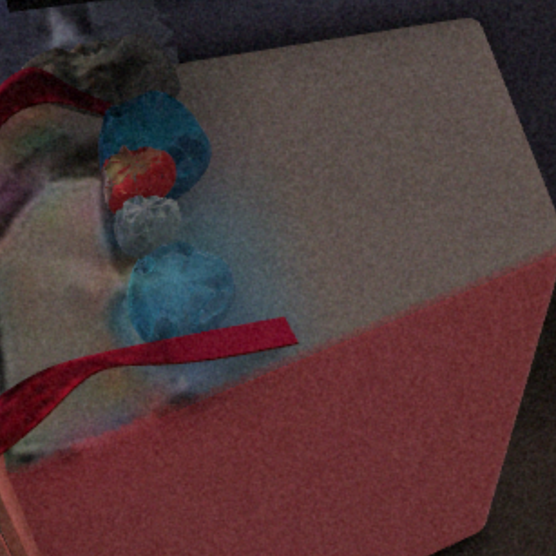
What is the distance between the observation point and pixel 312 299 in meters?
0.594

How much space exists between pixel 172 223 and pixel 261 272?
50 mm

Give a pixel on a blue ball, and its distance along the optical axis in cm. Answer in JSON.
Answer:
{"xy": [163, 281], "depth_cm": 56.5}

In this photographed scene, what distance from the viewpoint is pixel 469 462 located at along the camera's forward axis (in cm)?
76.9

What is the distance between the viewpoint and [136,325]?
56.3cm

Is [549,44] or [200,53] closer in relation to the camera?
[200,53]

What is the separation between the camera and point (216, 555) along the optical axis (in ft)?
2.322

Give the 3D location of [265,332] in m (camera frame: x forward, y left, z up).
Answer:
(0.575, 0.005, -0.024)

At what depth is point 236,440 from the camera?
0.613m

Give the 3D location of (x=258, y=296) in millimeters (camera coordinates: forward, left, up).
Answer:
(595, 9, -8)

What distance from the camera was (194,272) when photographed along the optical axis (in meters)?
0.568

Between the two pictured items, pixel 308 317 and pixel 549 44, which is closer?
pixel 308 317

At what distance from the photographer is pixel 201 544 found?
0.688 meters

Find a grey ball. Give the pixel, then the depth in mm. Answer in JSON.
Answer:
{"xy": [131, 234], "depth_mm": 568}

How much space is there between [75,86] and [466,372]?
9.42 inches

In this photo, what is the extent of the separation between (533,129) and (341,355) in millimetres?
258

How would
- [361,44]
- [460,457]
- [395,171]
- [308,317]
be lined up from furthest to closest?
1. [460,457]
2. [361,44]
3. [395,171]
4. [308,317]

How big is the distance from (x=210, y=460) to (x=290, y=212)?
0.397ft

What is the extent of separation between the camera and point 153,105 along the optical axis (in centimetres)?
61.9
